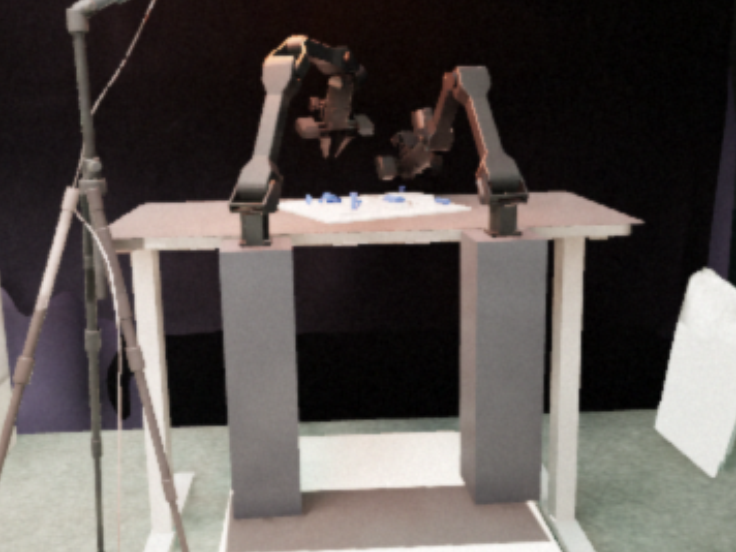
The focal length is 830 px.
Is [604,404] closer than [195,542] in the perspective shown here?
No

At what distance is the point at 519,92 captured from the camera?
8.704 feet

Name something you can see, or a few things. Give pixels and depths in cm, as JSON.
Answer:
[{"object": "white rectangular panel", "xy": [706, 418], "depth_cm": 258.7}, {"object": "white task board", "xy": [422, 207], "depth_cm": 206.6}]

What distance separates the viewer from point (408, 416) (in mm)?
2980

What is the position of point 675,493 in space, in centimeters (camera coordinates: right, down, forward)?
(87.7, 62.1, 242.9)

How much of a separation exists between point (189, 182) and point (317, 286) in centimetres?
55.5

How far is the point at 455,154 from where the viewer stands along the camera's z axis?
2.727 metres

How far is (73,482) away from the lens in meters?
2.517

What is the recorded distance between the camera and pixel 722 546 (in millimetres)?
2146

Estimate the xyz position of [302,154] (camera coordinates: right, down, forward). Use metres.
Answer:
(-0.212, -0.396, 2.690)

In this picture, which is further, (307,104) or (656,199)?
(656,199)

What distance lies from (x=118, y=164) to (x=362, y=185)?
31.36 inches

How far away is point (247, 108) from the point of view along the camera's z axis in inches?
102.55

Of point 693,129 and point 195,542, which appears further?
point 693,129

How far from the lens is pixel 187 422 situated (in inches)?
115.30

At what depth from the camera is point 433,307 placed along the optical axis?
9.505 ft

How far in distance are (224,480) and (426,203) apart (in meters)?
1.071

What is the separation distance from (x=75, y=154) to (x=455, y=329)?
4.607 feet
